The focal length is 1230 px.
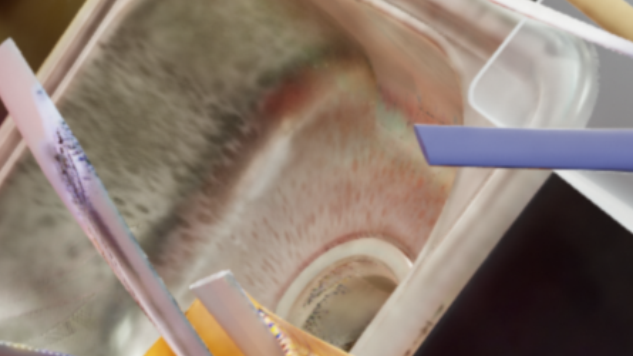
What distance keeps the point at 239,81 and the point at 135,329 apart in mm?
160

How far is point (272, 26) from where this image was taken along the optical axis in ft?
2.268

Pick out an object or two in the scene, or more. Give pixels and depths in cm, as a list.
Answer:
- metal spoon (14, 86): 29.6 cm

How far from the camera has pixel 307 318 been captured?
65.9 cm

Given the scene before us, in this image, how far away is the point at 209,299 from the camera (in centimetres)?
26.9

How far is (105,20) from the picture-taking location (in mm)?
676

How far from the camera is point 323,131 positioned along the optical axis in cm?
69.8

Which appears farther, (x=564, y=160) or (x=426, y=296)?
(x=426, y=296)

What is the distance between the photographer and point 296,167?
0.702 meters

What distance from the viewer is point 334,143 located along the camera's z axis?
27.03 inches

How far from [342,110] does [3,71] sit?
1.333 feet

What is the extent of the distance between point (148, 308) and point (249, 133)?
43.8 centimetres

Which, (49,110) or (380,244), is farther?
(380,244)

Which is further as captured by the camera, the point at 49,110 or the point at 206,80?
the point at 206,80

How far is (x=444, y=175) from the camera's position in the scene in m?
0.608

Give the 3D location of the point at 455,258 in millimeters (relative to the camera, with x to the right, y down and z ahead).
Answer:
(44, 25, 388)

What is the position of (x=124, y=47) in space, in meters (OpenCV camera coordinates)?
(-0.107, -0.073, 0.684)

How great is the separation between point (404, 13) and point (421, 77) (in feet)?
0.387
